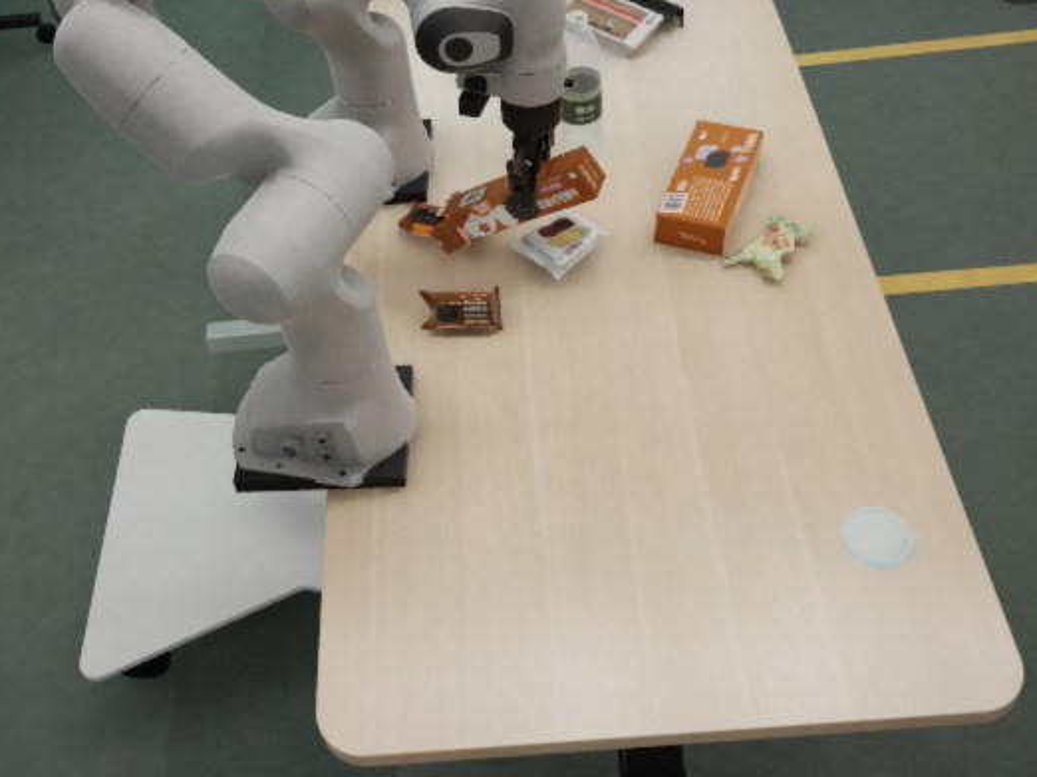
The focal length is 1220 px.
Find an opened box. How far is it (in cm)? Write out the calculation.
Pixel: (497, 207)
Opposite edges: (431, 231), (599, 167)
Apparent size = √((599 - 431)² + (231 - 167)²) = 180 px
Actual size ≈ 24.8 cm
Distance = focal length · actual size / apparent size = 1220 · 24.8 / 180 = 168.1 cm
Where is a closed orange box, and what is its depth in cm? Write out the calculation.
Pixel: (704, 177)
Opposite edges: (673, 173), (742, 200)
Apparent size = √((742 - 673)² + (200 - 173)²) = 74 px
Actual size ≈ 10.0 cm
Distance = focal length · actual size / apparent size = 1220 · 10.0 / 74 = 164.9 cm
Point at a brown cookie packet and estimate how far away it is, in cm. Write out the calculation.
Pixel: (467, 310)
Opposite edges: (431, 311), (500, 307)
Apparent size = √((500 - 431)² + (311 - 307)²) = 69 px
Actual size ≈ 8.8 cm
Distance = focal length · actual size / apparent size = 1220 · 8.8 / 69 = 155.6 cm
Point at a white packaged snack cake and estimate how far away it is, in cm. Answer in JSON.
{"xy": [549, 249], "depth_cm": 162.1}
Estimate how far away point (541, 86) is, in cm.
142.4
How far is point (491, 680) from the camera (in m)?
1.239
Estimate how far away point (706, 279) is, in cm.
159.0
